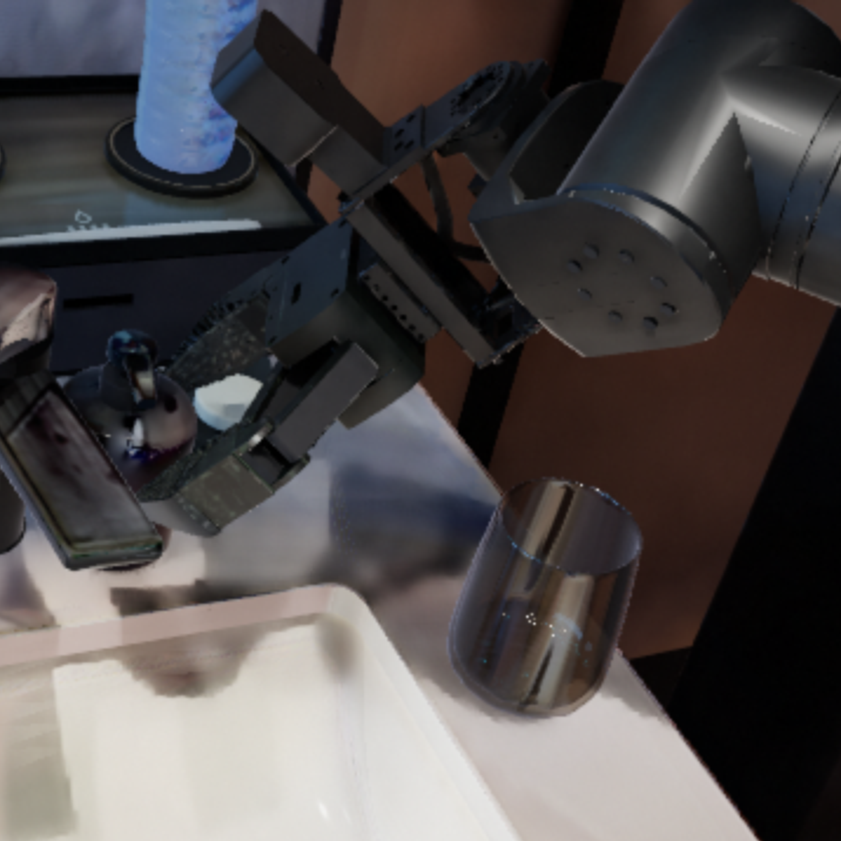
The estimated width of the stemless drinking glass at (522,611) is 7.5 cm.
In the real world, the longest dimension of the stemless drinking glass at (522,611) is about 11.3 cm.
